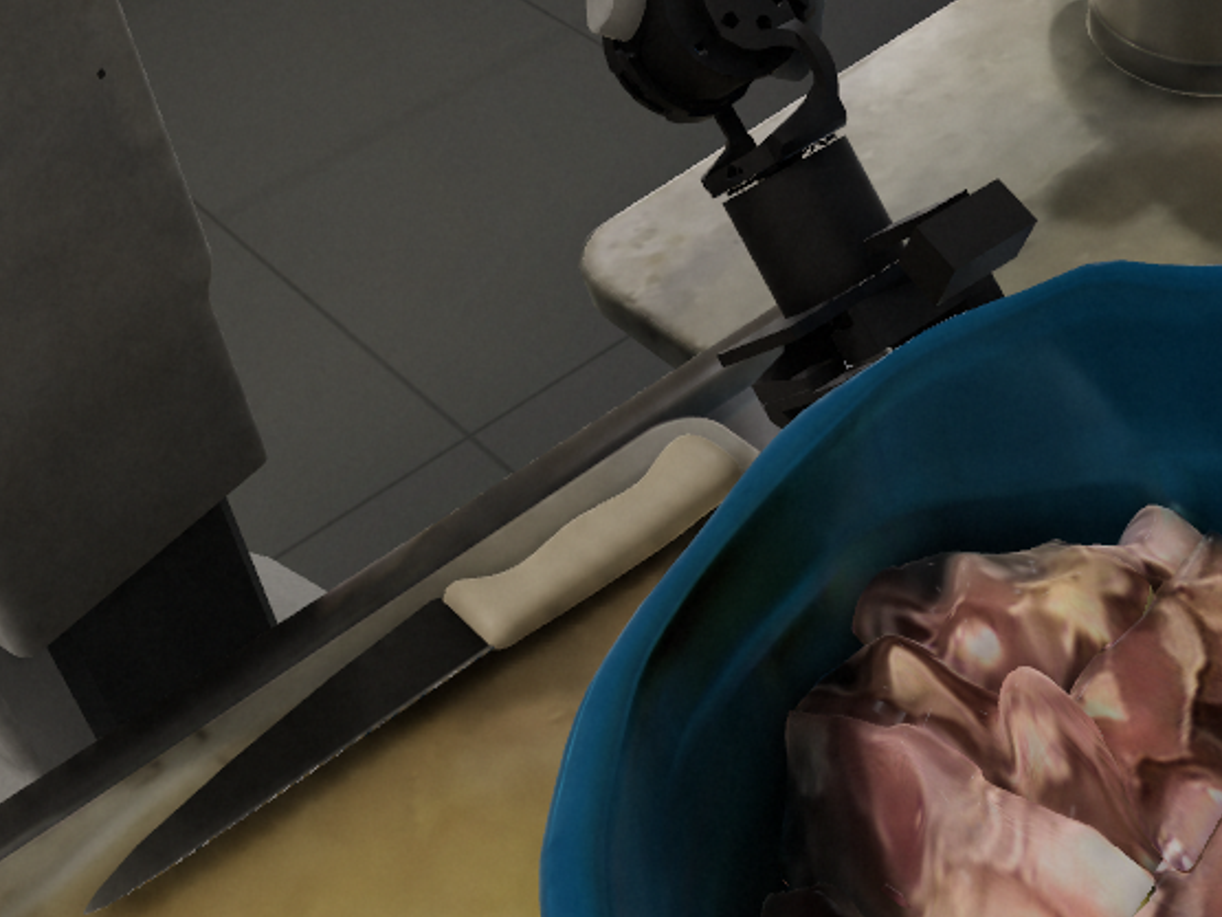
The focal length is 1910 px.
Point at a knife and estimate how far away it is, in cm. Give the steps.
Location: (434, 654)
Edge pixels: (160, 823), (729, 454)
Size in pixels = √((729 − 160)² + (823 − 454)²) = 678 px
True size ≈ 26.7 cm
Distance = focal length × true size / size in pixels = 1910 × 26.7 / 678 = 75.2 cm
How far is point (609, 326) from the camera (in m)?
2.276
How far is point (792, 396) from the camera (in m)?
0.762
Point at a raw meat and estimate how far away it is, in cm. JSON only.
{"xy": [902, 819], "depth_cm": 61.5}
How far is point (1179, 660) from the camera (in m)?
0.640
